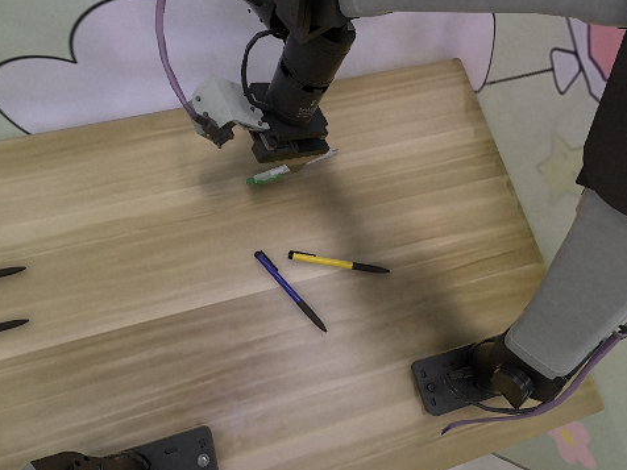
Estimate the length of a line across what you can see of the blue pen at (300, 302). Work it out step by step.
Real span ≈ 14.6 cm
Edges: (256, 251), (326, 332)
Span in the image = √((326 − 256)² + (332 − 251)²) = 107 px
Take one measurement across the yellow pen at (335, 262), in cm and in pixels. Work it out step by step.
Real span ≈ 14.7 cm
Edges: (287, 254), (389, 271)
Span in the image = √((389 − 287)² + (271 − 254)²) = 103 px
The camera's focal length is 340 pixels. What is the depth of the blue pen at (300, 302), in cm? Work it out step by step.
Distance = focal length × real span / span in the image = 340 × 14.6 / 107 = 46.4 cm
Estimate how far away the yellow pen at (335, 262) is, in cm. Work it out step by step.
Distance = focal length × real span / span in the image = 340 × 14.7 / 103 = 48.5 cm
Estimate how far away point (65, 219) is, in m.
0.464
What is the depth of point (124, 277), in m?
0.450
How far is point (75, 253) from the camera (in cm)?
45.3
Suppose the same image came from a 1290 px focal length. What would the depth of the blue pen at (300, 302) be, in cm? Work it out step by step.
Distance = focal length × real span / span in the image = 1290 × 14.6 / 107 = 176.0 cm
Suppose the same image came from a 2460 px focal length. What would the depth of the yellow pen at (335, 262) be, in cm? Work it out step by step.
Distance = focal length × real span / span in the image = 2460 × 14.7 / 103 = 351.1 cm
